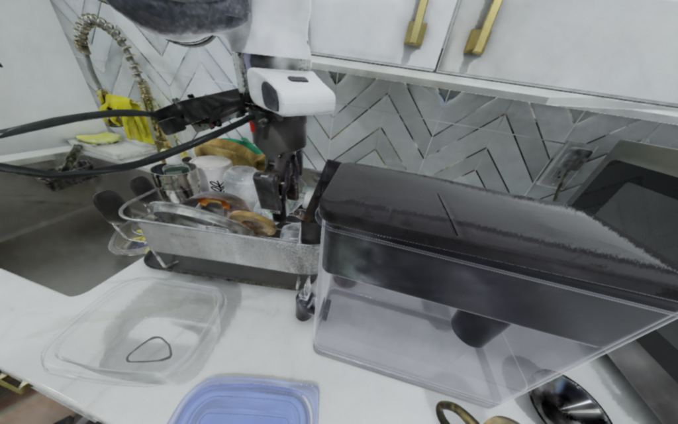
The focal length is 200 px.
**Depth-wise, which is further back, the clear rectangular container @ (x=102, y=332) or the brass faucet @ (x=147, y=99)? Use a full sentence.**
From the camera's viewpoint, the farther of the clear rectangular container @ (x=102, y=332) and the brass faucet @ (x=147, y=99) is the brass faucet.

**How much distance separates the camera from pixel (x=535, y=207)? Tell me briefly.**
The depth of pixel (x=535, y=207) is 20.6 cm.

**Camera distance of the white slab @ (x=125, y=146)? Use a full sentence.**
Along the camera's viewing axis, the white slab @ (x=125, y=146) is 82.1 cm out.

**Is the black dispenser lid @ (x=392, y=214) more than 30 cm from where the picture was taken?**
Nope

**the metal dish rack @ (x=186, y=240) further from lens than pixel (x=465, y=30)**
Yep

**Of the two, pixel (x=669, y=192) and pixel (x=467, y=250), which one is farther back? Use a full sentence.**
From the camera's viewpoint, the farther of pixel (x=669, y=192) and pixel (x=467, y=250) is pixel (x=669, y=192).

**How far away from the viewer does pixel (x=21, y=273) sit? Use a full sentence.**
Judging by eye, pixel (x=21, y=273) is 56.3 cm from the camera.

**Estimate the camera's range to pixel (x=528, y=99). Tell me briefly.**
Pixel (x=528, y=99) sits 46.7 cm from the camera.

